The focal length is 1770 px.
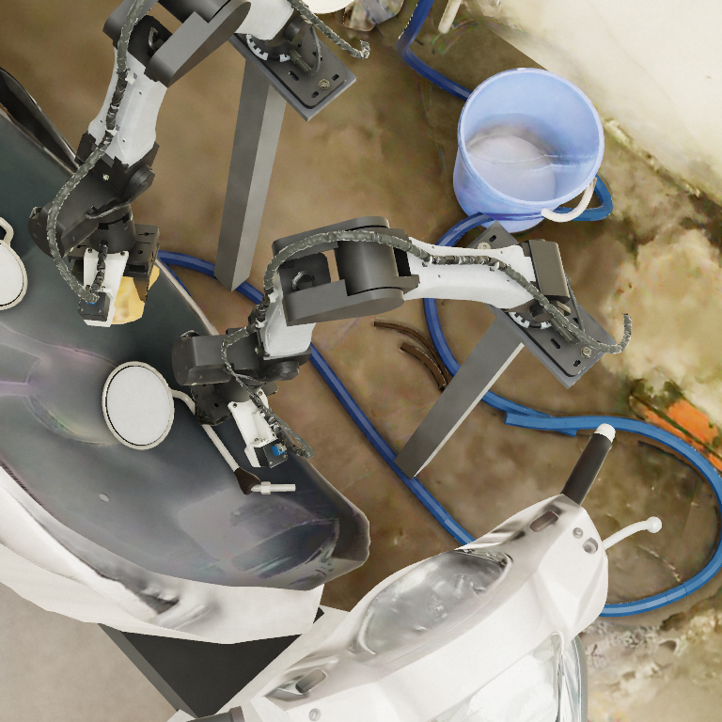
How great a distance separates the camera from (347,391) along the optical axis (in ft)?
10.258

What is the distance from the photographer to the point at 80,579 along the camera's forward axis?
92.53 inches

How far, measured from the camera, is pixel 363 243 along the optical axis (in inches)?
72.59

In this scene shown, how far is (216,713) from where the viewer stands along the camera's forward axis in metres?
2.621

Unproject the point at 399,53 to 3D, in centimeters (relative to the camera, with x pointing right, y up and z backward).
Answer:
(6.6, 53.6, -308.8)

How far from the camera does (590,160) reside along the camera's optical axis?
3.104m

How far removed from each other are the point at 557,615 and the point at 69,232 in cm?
70.4

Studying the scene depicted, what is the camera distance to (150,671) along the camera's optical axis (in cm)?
265.4

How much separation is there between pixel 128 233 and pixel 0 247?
206 mm

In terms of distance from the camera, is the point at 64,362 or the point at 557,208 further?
the point at 557,208

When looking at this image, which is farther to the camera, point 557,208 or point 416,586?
point 557,208

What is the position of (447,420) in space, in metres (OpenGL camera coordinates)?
(0.131, -0.090, -2.680)

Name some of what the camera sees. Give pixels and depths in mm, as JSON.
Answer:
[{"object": "round mirror", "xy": [136, 420], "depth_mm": 2258}, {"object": "brown curved strip", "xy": [439, 379], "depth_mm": 3155}, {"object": "blue water hose", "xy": [415, 26], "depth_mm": 2854}, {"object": "blue bucket", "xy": [500, 170], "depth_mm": 3284}]

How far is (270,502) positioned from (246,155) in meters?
0.536

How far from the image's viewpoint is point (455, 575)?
79.16 inches

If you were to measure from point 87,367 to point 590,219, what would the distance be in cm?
122.5

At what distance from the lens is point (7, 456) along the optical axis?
2.266 metres

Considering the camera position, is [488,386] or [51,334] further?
[488,386]
